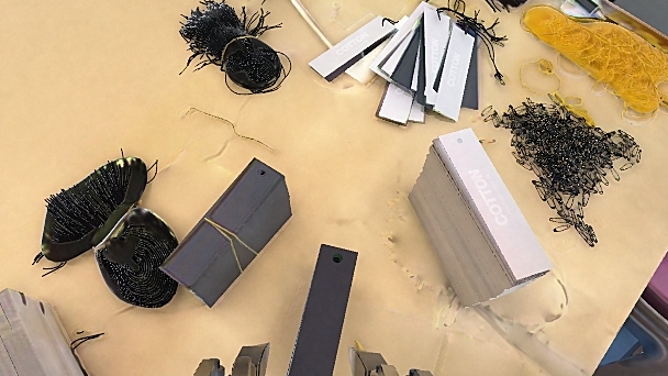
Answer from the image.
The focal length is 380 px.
**How much left-right adjustment before the fingers are lined up with the white tag at 471,162 (millimetres)?**
131 millimeters to the right.

**displacement to the point at 362,158, fingertip origin, gripper axes
Report lengths in millimetres.**
65 millimeters to the right, 154 millimeters up, 206 millimeters forward.

**Report the horizontal and vertical correction that brings the gripper in line with the point at 346,219. Report lengths in millimetres.**
44 millimeters to the right, 84 millimeters up.

